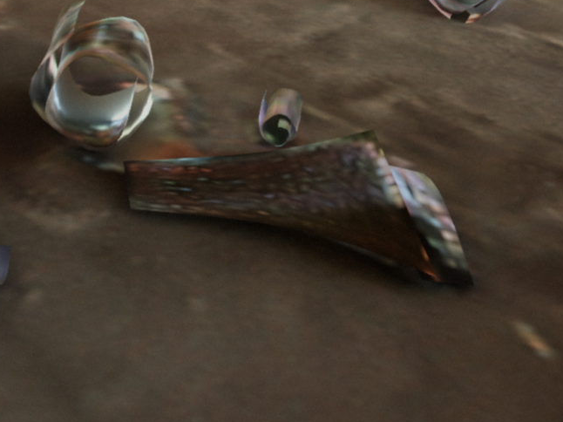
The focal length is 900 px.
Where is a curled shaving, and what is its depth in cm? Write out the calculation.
Pixel: (82, 126)
Edge pixels: (46, 54), (152, 104)
Size in the image = √((152 − 46)² + (104 − 54)²) = 117 px
Actual size ≈ 2.0 cm
Depth = focal length × actual size / size in the image = 900 × 2.0 / 117 = 15.4 cm
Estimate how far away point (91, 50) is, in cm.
15.3
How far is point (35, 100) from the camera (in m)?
0.163
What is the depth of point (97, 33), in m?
0.162
